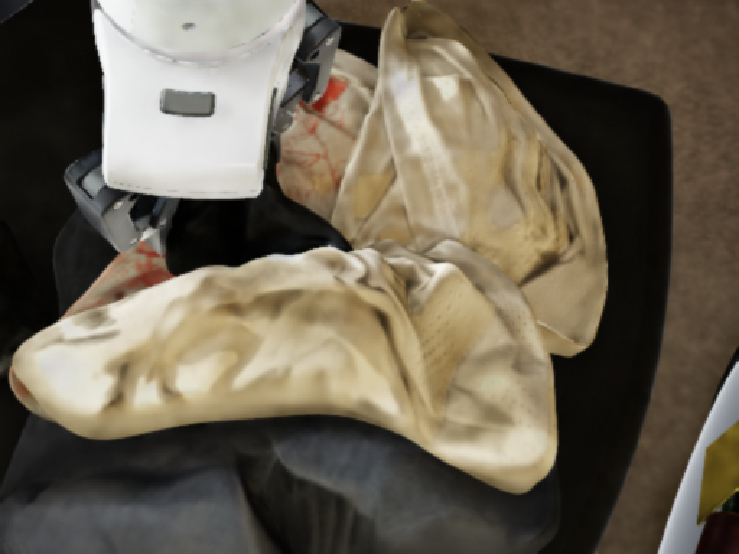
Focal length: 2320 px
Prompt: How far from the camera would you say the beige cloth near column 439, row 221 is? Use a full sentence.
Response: From the viewpoint of this photo, the beige cloth near column 439, row 221 is 1143 millimetres away.

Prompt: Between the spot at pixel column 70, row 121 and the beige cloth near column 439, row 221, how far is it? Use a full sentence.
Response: The vector from the beige cloth near column 439, row 221 to the spot at pixel column 70, row 121 has a length of 234 millimetres.

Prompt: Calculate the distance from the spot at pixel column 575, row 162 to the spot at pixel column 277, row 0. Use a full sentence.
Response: The Euclidean distance from the spot at pixel column 575, row 162 to the spot at pixel column 277, row 0 measures 367 millimetres.

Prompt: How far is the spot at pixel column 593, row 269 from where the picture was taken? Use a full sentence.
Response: The distance from the camera to the spot at pixel column 593, row 269 comes out to 1202 millimetres.

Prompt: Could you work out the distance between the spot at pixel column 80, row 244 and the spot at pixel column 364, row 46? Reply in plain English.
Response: Straight-line distance, the spot at pixel column 80, row 244 to the spot at pixel column 364, row 46: 215 millimetres.

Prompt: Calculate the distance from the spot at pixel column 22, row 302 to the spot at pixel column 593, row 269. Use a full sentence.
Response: Measured point to point, the spot at pixel column 22, row 302 and the spot at pixel column 593, row 269 are 294 millimetres apart.

